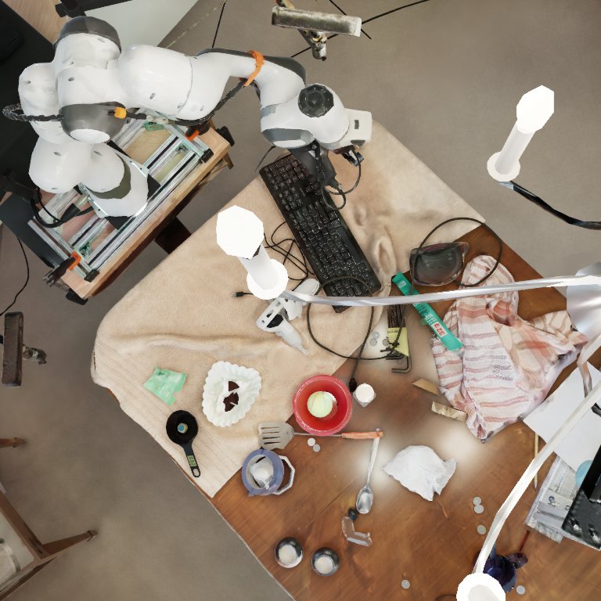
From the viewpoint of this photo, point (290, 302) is 1.55m away.
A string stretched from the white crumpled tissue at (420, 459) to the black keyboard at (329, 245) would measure 0.59m.
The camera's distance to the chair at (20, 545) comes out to 1.91m.
